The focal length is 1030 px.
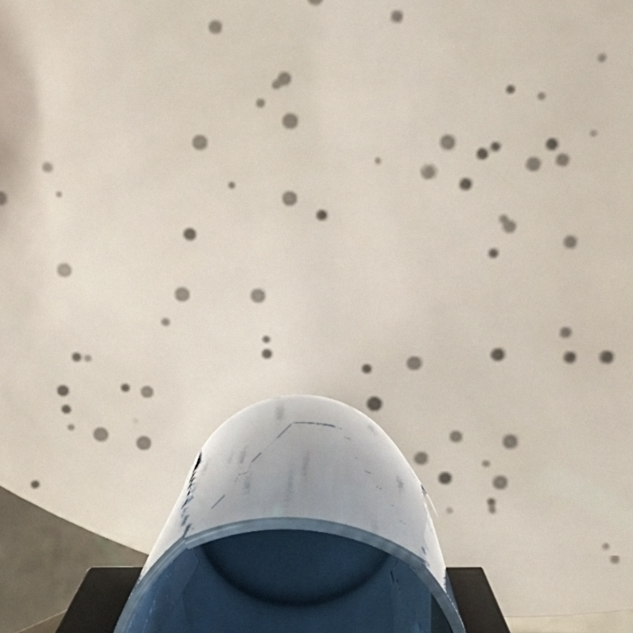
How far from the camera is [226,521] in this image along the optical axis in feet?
0.344

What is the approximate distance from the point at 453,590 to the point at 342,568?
5.4 centimetres

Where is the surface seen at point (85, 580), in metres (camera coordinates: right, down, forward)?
(-0.028, 0.032, 0.126)

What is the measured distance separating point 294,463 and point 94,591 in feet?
0.093

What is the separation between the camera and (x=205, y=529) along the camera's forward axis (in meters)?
0.104

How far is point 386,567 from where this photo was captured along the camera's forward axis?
6.77 inches

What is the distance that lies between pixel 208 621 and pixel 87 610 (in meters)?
0.044

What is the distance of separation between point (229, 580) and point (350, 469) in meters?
0.059

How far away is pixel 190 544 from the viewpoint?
104mm

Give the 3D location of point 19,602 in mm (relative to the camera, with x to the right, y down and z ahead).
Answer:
(-241, 232, 844)

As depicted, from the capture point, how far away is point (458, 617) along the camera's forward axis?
10.5cm

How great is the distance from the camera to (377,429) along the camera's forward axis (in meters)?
0.160

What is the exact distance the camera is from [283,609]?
174 mm

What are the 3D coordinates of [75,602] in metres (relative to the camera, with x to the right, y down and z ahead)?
(-0.028, 0.033, 0.121)

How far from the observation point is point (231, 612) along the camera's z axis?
16.7 centimetres

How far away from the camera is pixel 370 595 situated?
170mm
